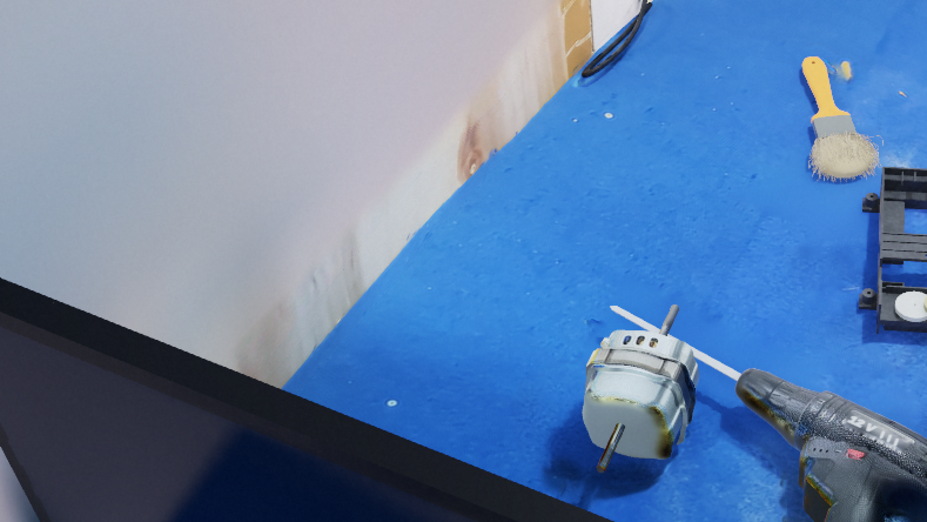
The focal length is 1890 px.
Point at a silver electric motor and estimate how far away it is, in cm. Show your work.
Position in the image: (656, 396)
Endpoints: (623, 330), (658, 459)
Apparent size = √((658 − 623)² + (459 − 330)²) = 134 px
True size ≈ 9.7 cm
Distance = focal length × true size / apparent size = 1890 × 9.7 / 134 = 136.8 cm
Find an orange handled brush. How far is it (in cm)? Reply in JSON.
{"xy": [830, 153], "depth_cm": 159.0}
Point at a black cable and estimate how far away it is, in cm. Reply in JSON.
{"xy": [636, 22], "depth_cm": 173.5}
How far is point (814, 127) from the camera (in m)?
1.625
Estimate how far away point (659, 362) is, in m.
1.349
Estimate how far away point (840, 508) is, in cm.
128.5
